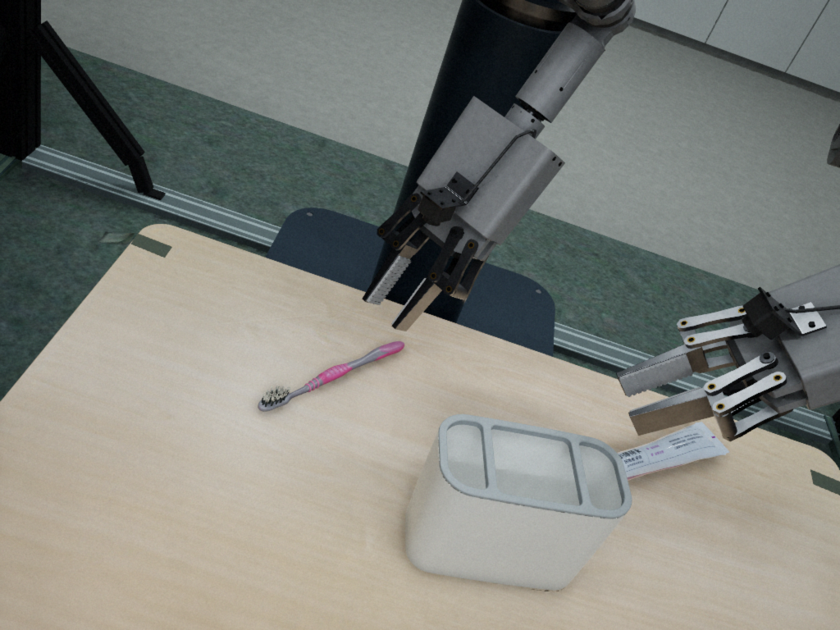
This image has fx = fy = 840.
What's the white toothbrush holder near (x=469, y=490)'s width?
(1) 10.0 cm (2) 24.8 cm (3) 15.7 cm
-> 3
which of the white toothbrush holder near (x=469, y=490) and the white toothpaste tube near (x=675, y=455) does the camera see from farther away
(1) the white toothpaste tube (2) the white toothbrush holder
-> 1
